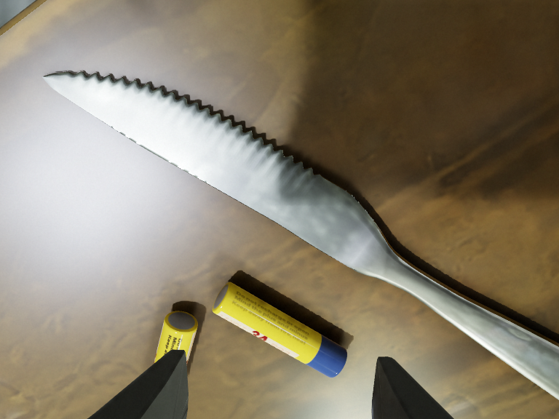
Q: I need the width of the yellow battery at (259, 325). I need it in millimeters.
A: 10 mm
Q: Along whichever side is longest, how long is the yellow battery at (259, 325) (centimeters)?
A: 4.4 cm
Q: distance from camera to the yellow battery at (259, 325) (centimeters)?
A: 16.7 cm
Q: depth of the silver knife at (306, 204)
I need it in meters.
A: 0.158 m
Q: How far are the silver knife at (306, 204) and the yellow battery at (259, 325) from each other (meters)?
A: 0.039 m
